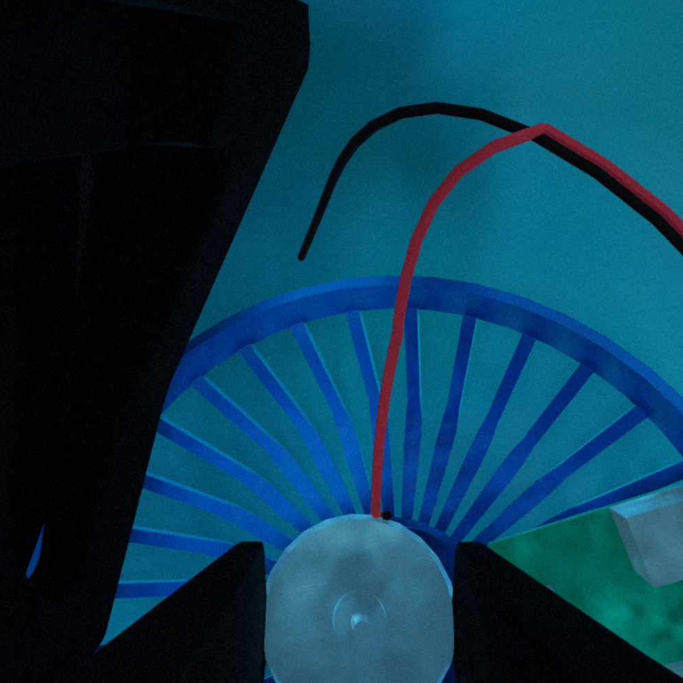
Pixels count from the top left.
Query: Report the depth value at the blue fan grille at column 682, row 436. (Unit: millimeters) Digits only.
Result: 68
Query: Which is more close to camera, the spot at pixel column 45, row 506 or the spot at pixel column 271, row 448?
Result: spot at pixel column 45, row 506
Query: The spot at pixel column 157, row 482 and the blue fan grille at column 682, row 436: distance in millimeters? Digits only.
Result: 68
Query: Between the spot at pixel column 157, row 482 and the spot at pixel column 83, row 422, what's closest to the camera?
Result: spot at pixel column 83, row 422
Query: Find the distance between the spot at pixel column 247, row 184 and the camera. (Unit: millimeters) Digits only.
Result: 66
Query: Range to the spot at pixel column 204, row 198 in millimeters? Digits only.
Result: 61
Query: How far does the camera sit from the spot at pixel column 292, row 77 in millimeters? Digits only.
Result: 64
